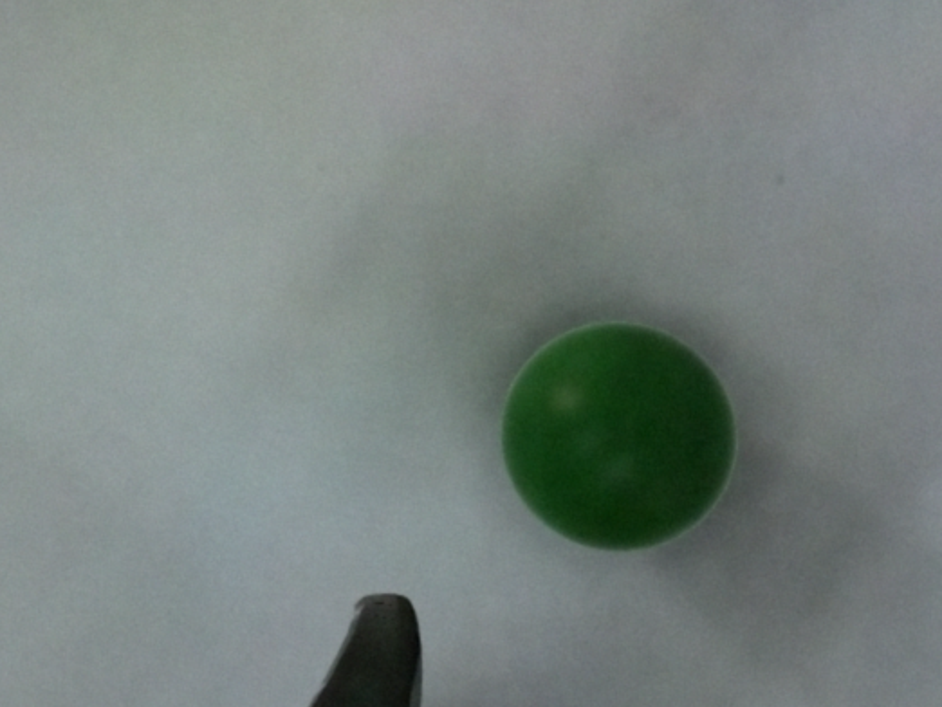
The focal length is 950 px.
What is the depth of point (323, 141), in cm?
20.0
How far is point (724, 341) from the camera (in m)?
0.204
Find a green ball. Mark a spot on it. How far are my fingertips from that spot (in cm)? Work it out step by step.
Where the fingertips would meet: at (714, 658), depth ≈ 11.8 cm
Green ball: at (630, 455), depth ≈ 16.0 cm
Forward = object depth - fingertip depth = 16.0 - 11.8 = 4.2 cm
Right of the fingertips ≈ -0.1 cm
Down from the fingertips ≈ -2.1 cm
Straight-line distance = sqrt(forward^2 + right^2 + down^2) = sqrt(4.2^2 + (-0.1)^2 + (-2.1)^2) = 4.7 cm
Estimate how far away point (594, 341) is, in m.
0.171
